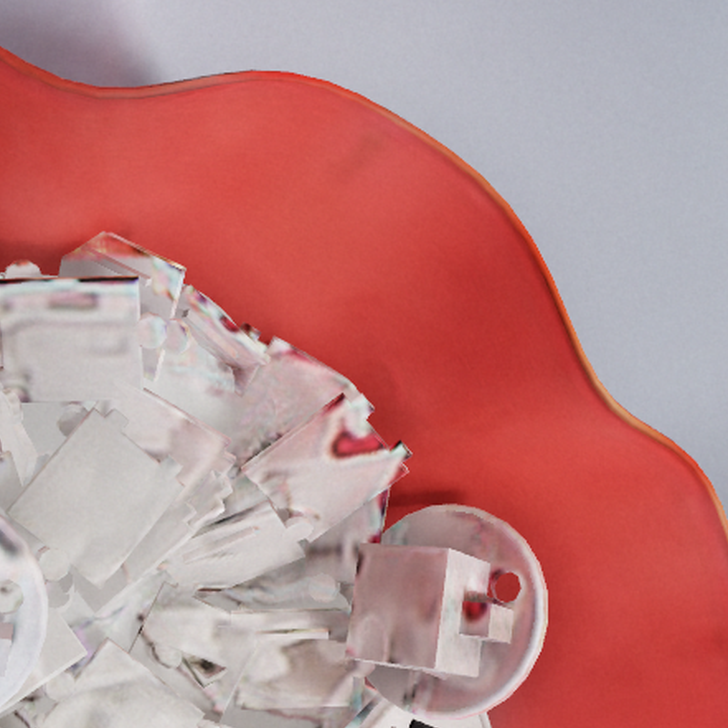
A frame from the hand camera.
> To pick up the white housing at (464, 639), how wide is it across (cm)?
About 2.8 cm.
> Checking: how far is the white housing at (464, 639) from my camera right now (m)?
0.180 m or so.
